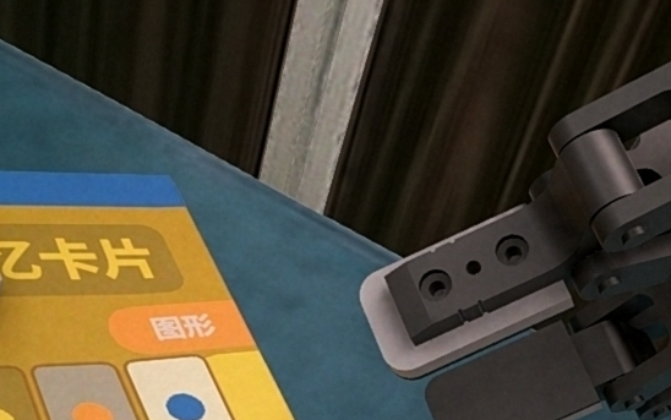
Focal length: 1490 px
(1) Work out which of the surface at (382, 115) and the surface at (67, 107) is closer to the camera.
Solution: Pretty sure it's the surface at (67, 107).
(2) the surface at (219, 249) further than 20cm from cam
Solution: Yes
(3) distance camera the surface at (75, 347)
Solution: Maybe 33cm.
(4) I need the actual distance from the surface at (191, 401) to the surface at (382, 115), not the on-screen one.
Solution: My estimate is 67cm.
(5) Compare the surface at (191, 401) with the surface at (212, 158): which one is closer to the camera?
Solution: The surface at (191, 401), I think.
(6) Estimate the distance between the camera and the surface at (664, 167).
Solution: Somewhere near 29cm.
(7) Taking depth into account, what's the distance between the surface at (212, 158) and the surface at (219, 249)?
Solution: Approximately 5cm.
